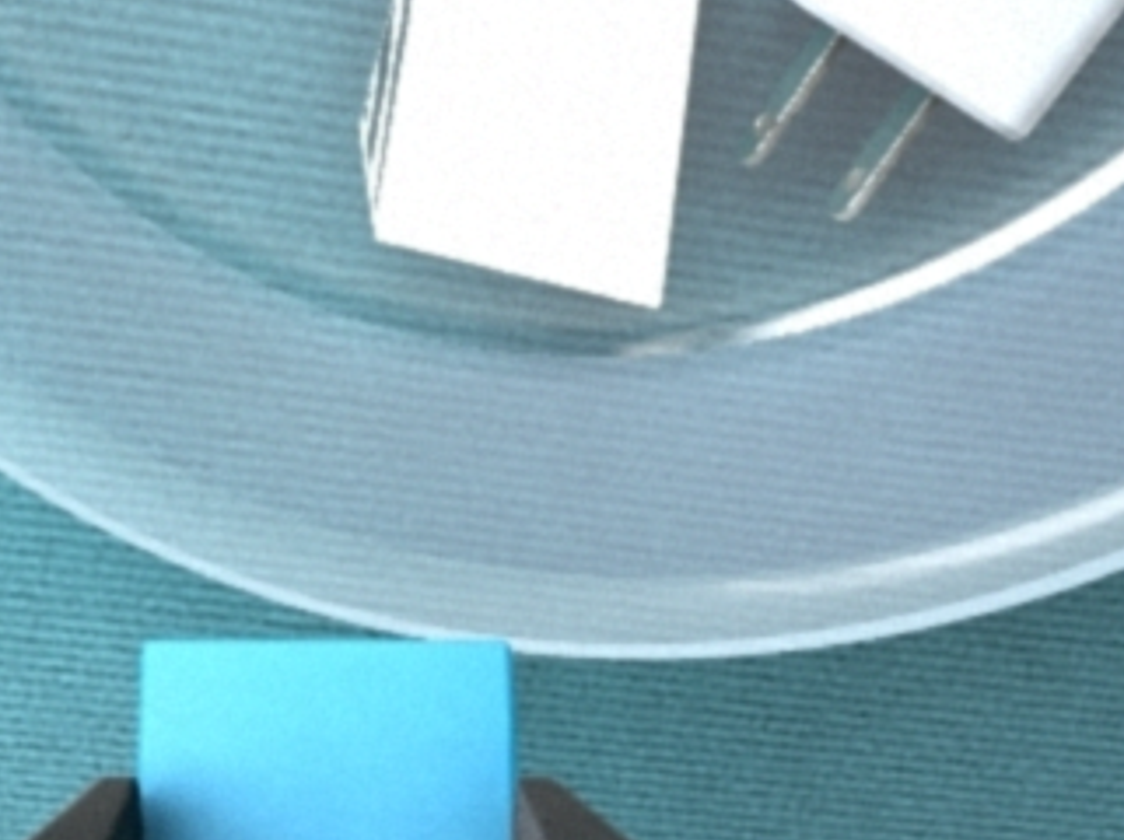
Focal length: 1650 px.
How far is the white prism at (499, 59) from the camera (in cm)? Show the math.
Real span ~ 3.3 cm
Edges: (381, 45), (689, 83)
Apparent span = sqrt((689 - 381)**2 + (83 - 45)**2) = 310 px
Distance = focal length * real span / apparent span = 1650 * 3.3 / 310 = 17.6 cm
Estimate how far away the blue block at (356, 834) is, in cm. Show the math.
Real span ~ 2.8 cm
Edges: (143, 834), (510, 834)
Apparent span = 510 - 143 = 367 px
Distance = focal length * real span / apparent span = 1650 * 2.8 / 367 = 12.6 cm
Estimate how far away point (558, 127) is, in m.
0.16
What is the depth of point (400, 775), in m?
0.13
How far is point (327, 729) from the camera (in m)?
0.13
